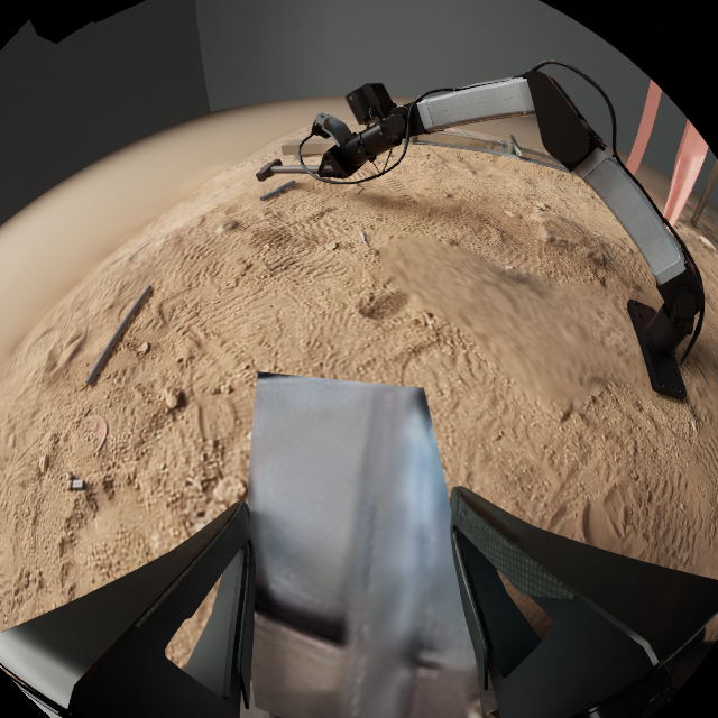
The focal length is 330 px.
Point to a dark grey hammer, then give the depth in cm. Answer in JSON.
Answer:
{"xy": [266, 174], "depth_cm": 66.4}

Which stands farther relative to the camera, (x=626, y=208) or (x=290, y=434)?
(x=626, y=208)

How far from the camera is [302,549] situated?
0.278ft

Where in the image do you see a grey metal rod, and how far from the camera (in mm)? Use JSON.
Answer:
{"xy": [117, 333], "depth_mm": 395}

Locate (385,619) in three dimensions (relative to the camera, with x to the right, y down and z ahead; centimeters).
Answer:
(0.7, 7.3, 7.1)

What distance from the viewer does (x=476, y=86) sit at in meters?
0.331

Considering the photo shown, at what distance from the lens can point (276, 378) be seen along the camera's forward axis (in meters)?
0.126

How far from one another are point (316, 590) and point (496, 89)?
0.515 meters

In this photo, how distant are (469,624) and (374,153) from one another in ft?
2.044

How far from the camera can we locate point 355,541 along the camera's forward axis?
0.284 ft

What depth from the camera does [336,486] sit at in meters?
0.098

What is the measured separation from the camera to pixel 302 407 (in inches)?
4.62

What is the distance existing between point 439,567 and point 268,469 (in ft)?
0.205

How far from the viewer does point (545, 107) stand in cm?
26.2

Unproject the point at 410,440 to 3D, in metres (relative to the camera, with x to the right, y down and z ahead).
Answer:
(0.018, 0.028, 0.109)

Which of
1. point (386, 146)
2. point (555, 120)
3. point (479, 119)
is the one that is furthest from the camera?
point (386, 146)

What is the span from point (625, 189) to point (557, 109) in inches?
5.11

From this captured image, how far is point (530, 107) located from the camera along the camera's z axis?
0.285 m

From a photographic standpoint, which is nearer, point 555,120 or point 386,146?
point 555,120
